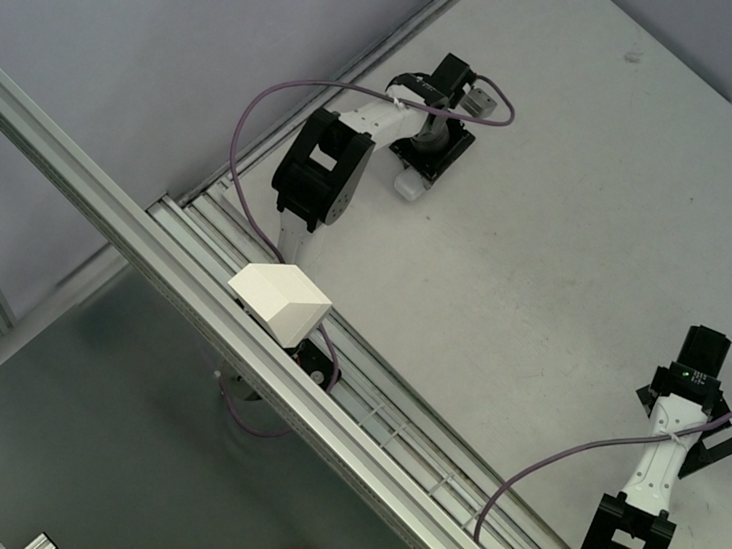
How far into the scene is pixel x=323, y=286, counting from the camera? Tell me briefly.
About 2.52m.

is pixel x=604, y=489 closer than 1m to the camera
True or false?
false

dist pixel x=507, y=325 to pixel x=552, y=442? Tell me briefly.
Estimated: 0.20m.

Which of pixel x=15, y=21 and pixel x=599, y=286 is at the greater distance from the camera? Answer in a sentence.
Pixel x=599, y=286 lies farther out.

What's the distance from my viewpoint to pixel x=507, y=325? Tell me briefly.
Around 2.49m.

